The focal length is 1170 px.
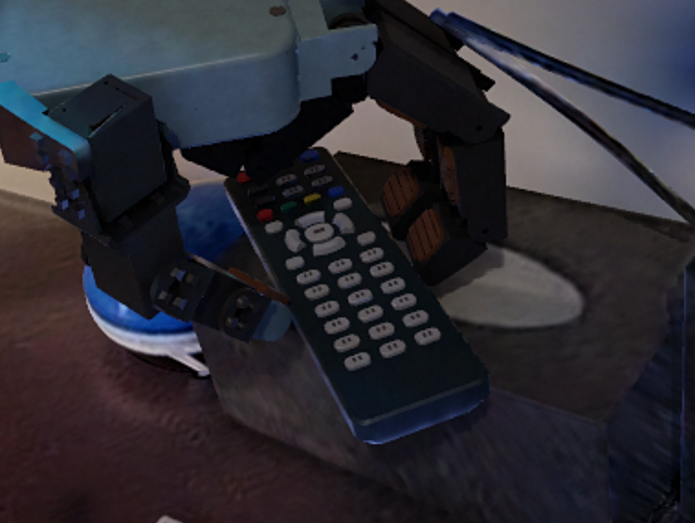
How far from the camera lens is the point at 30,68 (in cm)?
32.9

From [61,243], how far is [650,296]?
36.0 centimetres

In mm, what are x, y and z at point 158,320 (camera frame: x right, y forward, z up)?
(-85, 520, -26)

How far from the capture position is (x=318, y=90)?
0.351 m

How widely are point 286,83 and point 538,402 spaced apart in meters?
0.139

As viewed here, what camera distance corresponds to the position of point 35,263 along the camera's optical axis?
0.650m

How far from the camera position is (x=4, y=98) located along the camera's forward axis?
1.017ft

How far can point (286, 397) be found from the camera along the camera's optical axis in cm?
48.0

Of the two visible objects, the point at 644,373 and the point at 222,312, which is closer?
the point at 222,312

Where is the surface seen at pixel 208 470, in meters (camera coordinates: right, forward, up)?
(-0.060, 0.502, -0.090)

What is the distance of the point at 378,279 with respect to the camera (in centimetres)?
41.0

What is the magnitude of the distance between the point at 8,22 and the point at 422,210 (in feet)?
0.540

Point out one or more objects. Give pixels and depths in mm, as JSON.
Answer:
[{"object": "black television remote control", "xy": [325, 222], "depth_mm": 442}]

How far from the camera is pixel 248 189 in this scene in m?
0.466

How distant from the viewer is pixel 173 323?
0.518 metres

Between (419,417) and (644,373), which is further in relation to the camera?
(644,373)

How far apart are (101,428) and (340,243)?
0.573 feet

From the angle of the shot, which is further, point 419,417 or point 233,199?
point 233,199
